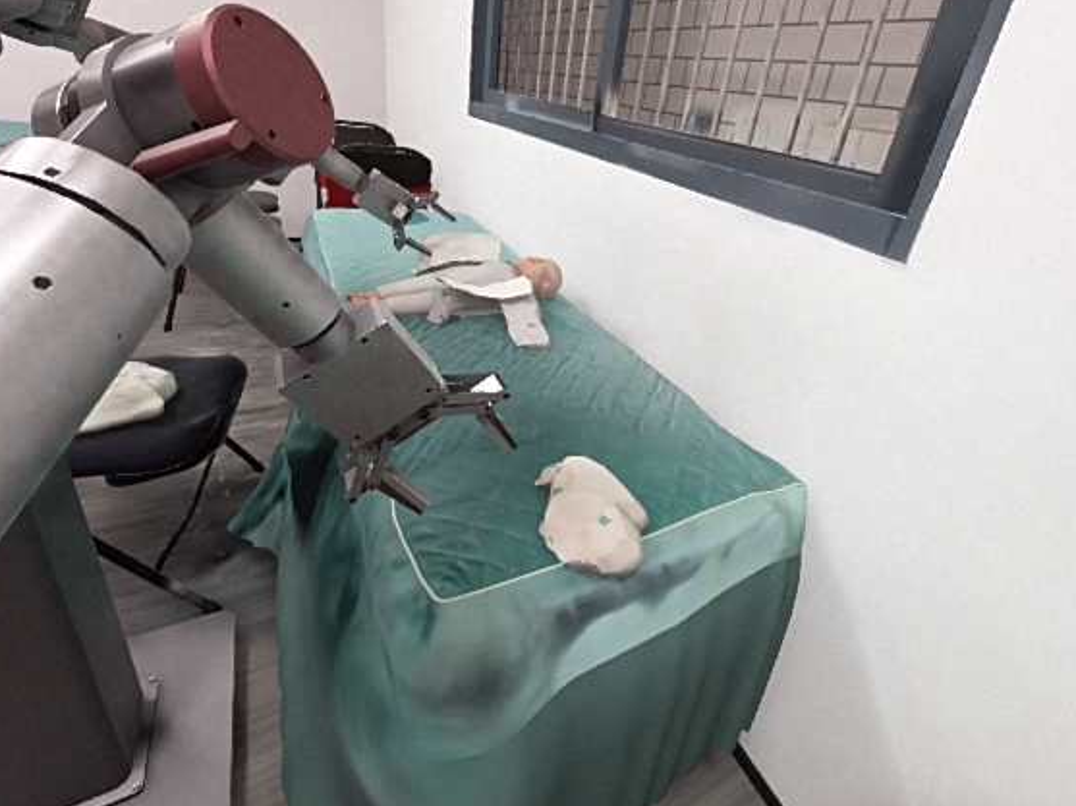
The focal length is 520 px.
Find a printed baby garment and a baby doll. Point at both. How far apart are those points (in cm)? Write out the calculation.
Printed baby garment: pixel (578, 536), depth ≈ 60.8 cm
Baby doll: pixel (491, 288), depth ≈ 117.8 cm
Offset in the image plane ≈ 40.0 cm
Depth offset = 117.8 - 60.8 = 57.0 cm
Straight-line distance = √(offset in the image plane² + depth offset²) = √(40.0² + 57.0²) = 69.6 cm
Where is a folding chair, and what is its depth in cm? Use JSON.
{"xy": [198, 379], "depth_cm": 121.5}
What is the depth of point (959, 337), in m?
0.62
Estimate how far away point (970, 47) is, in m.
0.60
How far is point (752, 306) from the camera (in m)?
0.89
